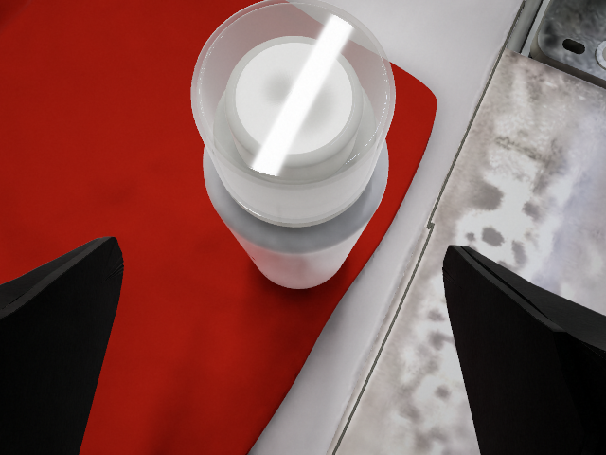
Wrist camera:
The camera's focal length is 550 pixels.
**Estimate the camera's range to the spot at pixel (247, 240).**
126mm

**Tell me the distance between the camera and the spot at pixel (525, 304).**
101mm

**Checking: how far is the spot at pixel (447, 42) from my camera right now?**
273mm

**Let me know the depth of the spot at pixel (130, 212).**
251mm

